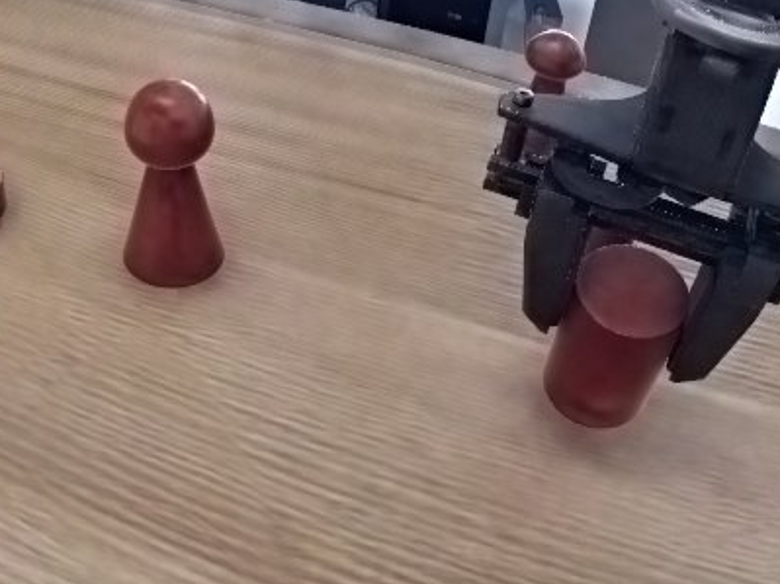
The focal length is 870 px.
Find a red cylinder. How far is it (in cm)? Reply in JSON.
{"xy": [597, 366], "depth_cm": 23.3}
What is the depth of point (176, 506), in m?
0.233
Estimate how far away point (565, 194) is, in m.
0.219
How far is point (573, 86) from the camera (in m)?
0.441
